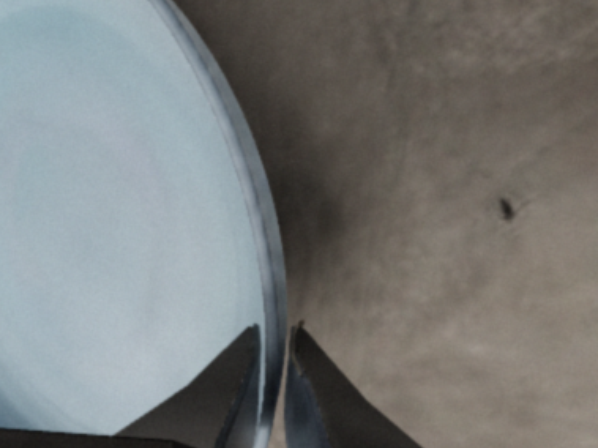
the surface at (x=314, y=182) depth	18 cm
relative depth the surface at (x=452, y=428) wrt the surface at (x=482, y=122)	3 cm
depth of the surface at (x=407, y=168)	17 cm
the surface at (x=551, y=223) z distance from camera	15 cm
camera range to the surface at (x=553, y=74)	14 cm
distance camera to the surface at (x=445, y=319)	17 cm
